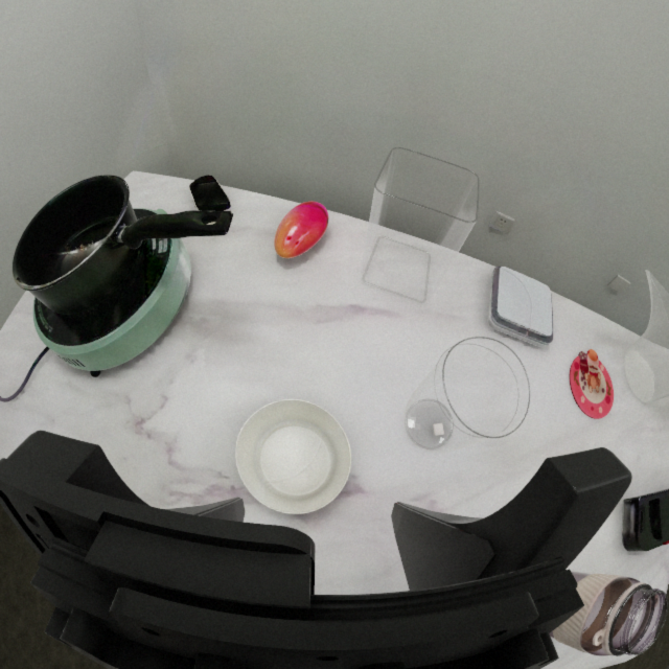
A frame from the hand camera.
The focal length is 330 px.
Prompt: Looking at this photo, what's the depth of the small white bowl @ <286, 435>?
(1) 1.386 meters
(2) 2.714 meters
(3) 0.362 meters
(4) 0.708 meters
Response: 3

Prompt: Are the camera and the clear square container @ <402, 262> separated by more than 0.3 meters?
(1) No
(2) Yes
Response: 2

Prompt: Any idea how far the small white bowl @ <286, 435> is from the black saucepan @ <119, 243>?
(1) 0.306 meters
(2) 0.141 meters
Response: 1

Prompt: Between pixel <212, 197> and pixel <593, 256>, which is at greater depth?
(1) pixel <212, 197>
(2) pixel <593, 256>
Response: 2

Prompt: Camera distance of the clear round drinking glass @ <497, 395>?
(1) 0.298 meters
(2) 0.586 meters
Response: 1

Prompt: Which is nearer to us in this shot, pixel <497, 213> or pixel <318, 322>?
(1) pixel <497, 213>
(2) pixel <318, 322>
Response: 2

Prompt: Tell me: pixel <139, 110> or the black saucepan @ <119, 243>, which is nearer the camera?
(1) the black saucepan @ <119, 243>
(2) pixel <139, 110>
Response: 1

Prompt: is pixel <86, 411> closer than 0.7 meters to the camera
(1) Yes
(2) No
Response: 1

